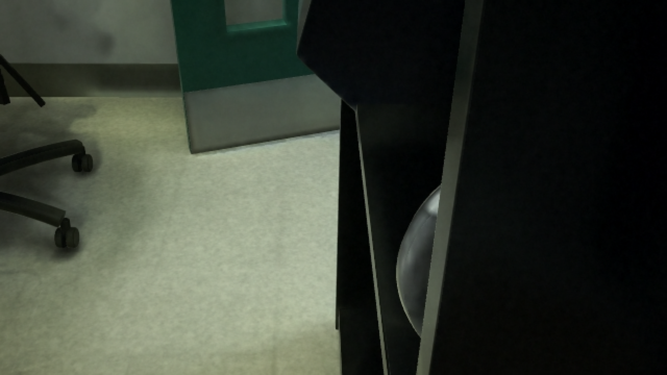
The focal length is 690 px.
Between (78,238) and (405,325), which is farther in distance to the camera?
(78,238)

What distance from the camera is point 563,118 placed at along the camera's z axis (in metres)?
0.241

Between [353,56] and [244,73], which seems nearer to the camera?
[353,56]

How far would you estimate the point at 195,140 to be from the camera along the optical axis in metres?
2.080

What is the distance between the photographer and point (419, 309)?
16.31 inches

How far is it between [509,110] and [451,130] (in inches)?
1.27

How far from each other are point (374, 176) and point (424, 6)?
220 millimetres

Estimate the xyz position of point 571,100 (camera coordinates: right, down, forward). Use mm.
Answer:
(82, -30, 237)

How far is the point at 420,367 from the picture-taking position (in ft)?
1.138

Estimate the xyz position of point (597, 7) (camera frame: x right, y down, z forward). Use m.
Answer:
(0.083, -0.057, 0.218)

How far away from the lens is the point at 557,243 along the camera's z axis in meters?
0.275

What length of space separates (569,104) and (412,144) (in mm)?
587

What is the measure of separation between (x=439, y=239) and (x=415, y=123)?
0.582 metres

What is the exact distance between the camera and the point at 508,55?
227mm

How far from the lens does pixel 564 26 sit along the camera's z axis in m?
0.221

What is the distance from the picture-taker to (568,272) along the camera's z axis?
285 millimetres

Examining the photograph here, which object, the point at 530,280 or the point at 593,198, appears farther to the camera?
the point at 530,280
